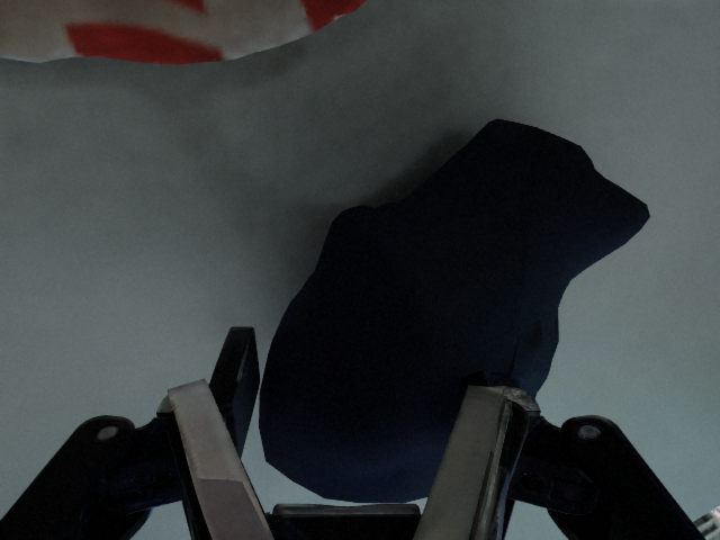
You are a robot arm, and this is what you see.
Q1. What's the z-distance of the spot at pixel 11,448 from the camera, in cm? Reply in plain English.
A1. From the lens, the spot at pixel 11,448 is about 20.6 centimetres away.

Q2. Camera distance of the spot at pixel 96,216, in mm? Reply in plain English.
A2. The spot at pixel 96,216 appears at a camera distance of 185 millimetres.

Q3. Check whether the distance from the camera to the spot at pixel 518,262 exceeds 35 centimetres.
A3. no

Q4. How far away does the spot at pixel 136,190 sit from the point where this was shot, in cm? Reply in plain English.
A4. The spot at pixel 136,190 appears at a camera distance of 18.7 centimetres.

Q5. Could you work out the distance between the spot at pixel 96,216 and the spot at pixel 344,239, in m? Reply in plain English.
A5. The spot at pixel 96,216 and the spot at pixel 344,239 are 0.090 metres apart.

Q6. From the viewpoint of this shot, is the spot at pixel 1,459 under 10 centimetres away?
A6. no

